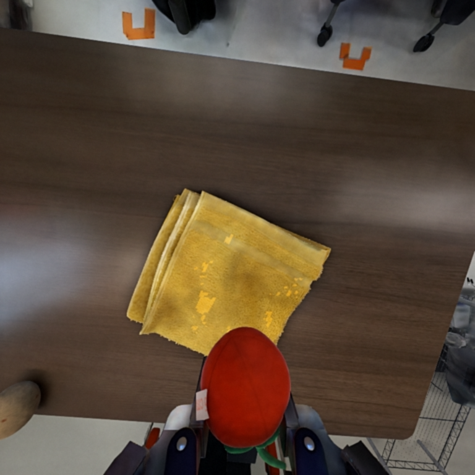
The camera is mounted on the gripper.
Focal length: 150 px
1. Does the hand's line of travel pass the yellow towel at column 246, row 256 at a distance of 3.5 cm or less?
1) No
2) Yes
1)
2. If the gripper moves 3 cm in the direction it points, is it still short of the yellow towel, or not?
1) Yes
2) No
1)
